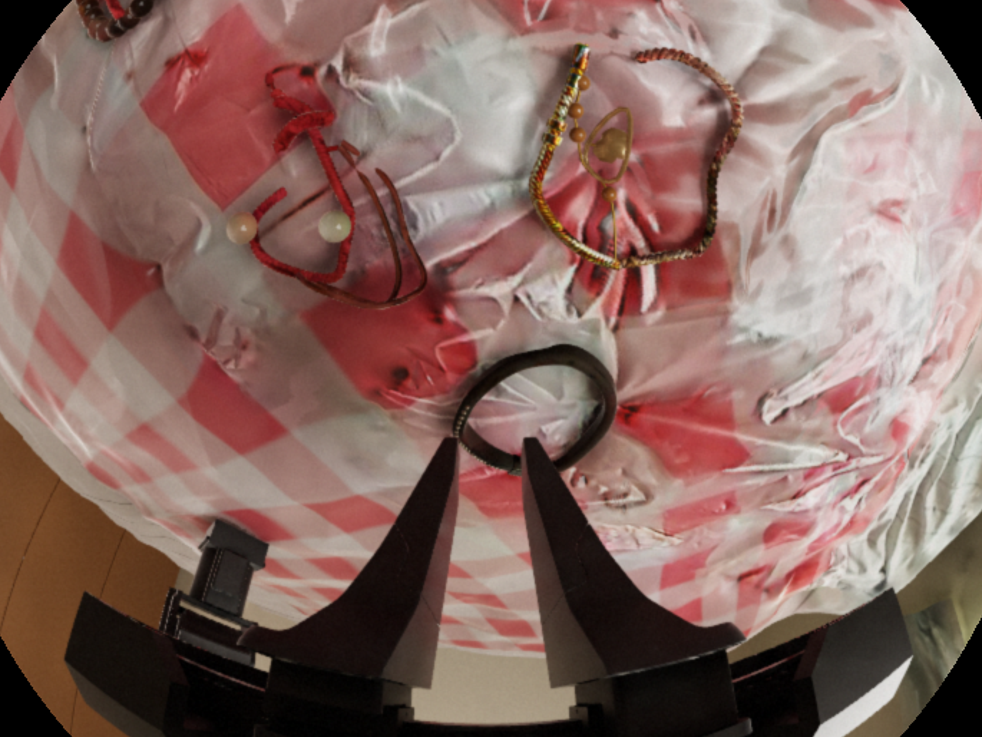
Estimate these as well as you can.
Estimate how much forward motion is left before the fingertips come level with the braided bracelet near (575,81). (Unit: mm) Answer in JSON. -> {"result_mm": 40}
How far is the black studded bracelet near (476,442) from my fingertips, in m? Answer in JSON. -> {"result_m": 0.065}
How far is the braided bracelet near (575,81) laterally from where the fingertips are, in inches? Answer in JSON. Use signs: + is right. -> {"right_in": 0.9}
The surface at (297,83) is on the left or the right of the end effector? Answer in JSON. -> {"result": "left"}
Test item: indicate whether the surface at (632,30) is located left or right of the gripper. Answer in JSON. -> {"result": "right"}
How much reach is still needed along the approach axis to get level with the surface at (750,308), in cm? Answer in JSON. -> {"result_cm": 4.7}
